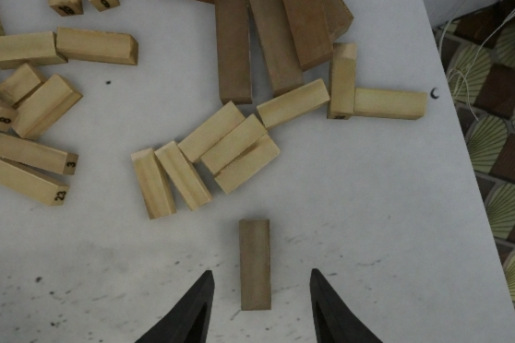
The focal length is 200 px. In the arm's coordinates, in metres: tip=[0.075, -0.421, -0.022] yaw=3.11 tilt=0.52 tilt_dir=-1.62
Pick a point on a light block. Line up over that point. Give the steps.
Light block: pixel (211, 161)
Spot straight below the gripper: (262, 255)
Gap right in the picture ≈ -0.036 m
Gap up in the picture ≈ 0.068 m
Picture right, in the arm's axes = (cos(yaw), sin(yaw)) = (cos(3.11), sin(3.11)) = (-1.000, 0.032)
Picture up, in the arm's axes = (-sin(yaw), cos(yaw)) = (-0.032, -1.000)
Move = gap right · picture right + gap up · picture up = -0.036 · (-1.000, 0.032) + 0.068 · (-0.032, -1.000) = (0.034, -0.069) m
Goal = tip + move = (0.075, -0.421) + (0.034, -0.069) = (0.109, -0.490) m
Distance to move = √(0.034² + (-0.069)²) = 0.077 m
Lined up to begin with (within 0.02 m)? 0.077 ≥ 0.02, so no
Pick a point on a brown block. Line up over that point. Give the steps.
Brown block: pixel (256, 279)
Spot straight below the gripper: (262, 255)
Gap right in the picture ≈ -0.004 m
Gap up in the picture ≈ -0.018 m
Picture right, in the arm's axes = (cos(yaw), sin(yaw)) = (cos(3.11), sin(3.11)) = (-1.000, 0.032)
Picture up, in the arm's axes = (-sin(yaw), cos(yaw)) = (-0.032, -1.000)
Move = gap right · picture right + gap up · picture up = -0.004 · (-1.000, 0.032) + (-0.018) · (-0.032, -1.000) = (0.005, 0.018) m
Goal = tip + move = (0.075, -0.421) + (0.005, 0.018) = (0.080, -0.403) m
Distance to move = √(0.005² + 0.018²) = 0.019 m
Lined up to begin with (within 0.02 m)? 0.019 < 0.02, so yes
